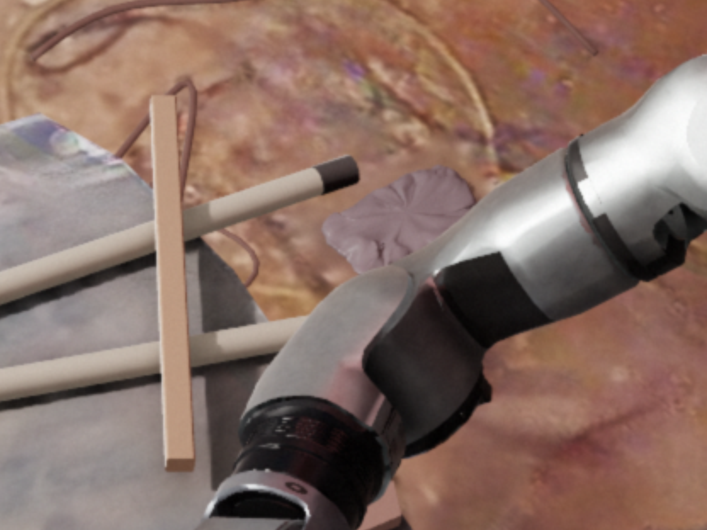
By what amount is point (223, 423) deeper than point (281, 369) (centimeters)?
Answer:
19.4 cm
By what amount is point (19, 350) deeper than point (291, 515) (centimeters)?
Answer:
25.8 cm
Is point (150, 299) at less than 200 cm from the camera?
Answer:
yep
Depth estimate for point (216, 422), please. Answer in centimeters.
Answer:
115.2 cm
How far is point (45, 155) from point (19, 350) (centimeters)?
Answer:
13.8 cm
How far is point (45, 155) from me, looking through this camera (centimeters)?
Answer:
125.7 cm
